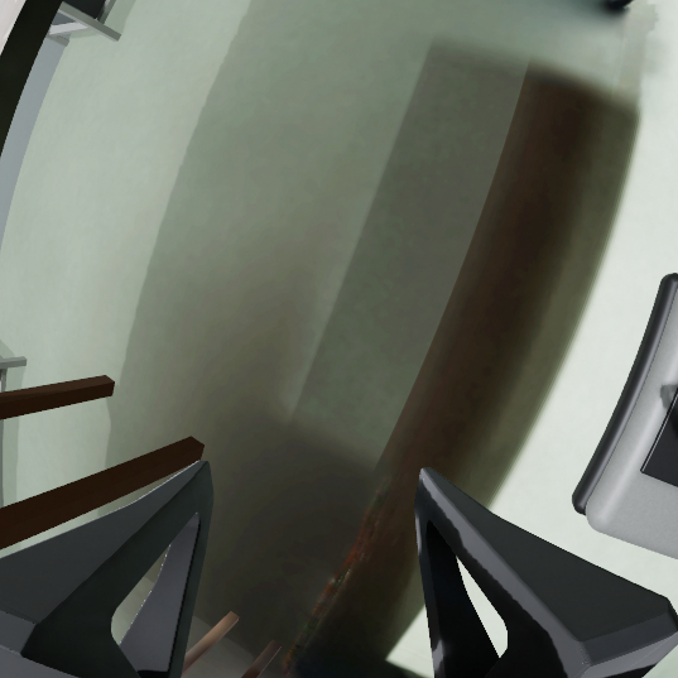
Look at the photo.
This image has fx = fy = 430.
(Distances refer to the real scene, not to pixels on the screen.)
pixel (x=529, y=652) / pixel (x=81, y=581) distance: 6cm
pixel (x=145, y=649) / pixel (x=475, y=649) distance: 7cm
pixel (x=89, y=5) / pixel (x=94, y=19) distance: 7cm
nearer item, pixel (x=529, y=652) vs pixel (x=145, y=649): Pixel (x=529, y=652)
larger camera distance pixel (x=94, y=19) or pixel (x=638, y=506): Pixel (x=94, y=19)
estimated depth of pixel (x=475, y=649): 8cm
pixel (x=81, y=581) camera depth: 5cm
